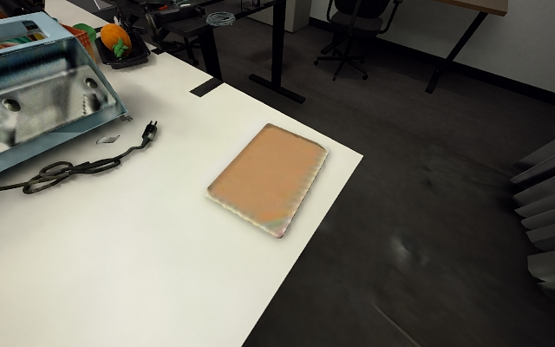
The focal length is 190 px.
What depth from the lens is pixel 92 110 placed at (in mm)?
437

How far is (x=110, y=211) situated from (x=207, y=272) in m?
0.24

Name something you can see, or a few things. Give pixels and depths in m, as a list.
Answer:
- large fruit plush toy (111, 36): 0.642 m
- brown cutting board (277, 190): 0.420 m

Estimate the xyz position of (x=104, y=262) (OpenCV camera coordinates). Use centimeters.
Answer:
(-30.0, 15.4, 33.6)

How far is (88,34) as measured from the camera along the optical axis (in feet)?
2.42

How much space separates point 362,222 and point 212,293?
110.9 centimetres

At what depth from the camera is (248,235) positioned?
375mm

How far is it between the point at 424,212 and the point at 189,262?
1468 mm

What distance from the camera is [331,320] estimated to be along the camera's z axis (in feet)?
3.04

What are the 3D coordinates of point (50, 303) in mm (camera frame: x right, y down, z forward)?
(-351, 201, 300)

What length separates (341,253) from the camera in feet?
3.61

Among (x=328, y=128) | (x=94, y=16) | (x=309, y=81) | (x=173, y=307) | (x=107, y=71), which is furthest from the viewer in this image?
(x=309, y=81)

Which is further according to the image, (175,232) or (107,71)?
(107,71)

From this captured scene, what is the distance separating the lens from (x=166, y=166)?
0.46m

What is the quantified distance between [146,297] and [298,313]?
0.84 metres

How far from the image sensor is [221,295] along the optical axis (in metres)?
0.32

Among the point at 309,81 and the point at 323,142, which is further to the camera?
the point at 309,81

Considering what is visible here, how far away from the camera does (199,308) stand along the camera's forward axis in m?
0.31
